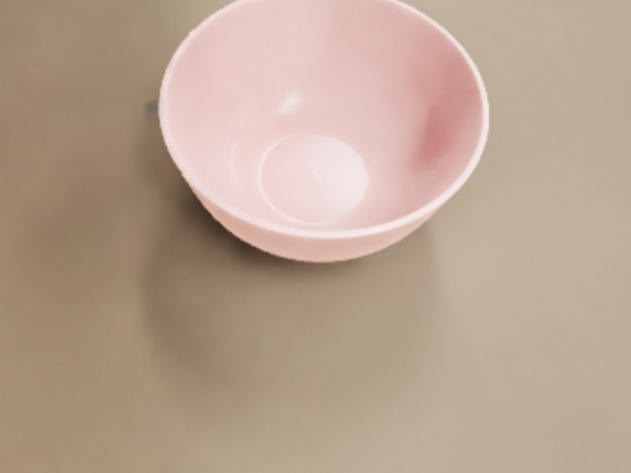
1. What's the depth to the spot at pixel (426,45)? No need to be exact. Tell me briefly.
It's 0.26 meters away.
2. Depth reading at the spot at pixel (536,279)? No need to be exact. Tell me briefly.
It's 0.26 meters away.
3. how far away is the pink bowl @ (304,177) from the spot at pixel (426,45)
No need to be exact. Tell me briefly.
0.07 meters or so.
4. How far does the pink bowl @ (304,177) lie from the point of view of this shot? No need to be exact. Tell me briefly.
That's 0.28 meters.
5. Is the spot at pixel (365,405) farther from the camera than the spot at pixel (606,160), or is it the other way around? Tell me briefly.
The spot at pixel (606,160) is more distant.
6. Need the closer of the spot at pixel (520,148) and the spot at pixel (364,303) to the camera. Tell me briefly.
That's the spot at pixel (364,303).
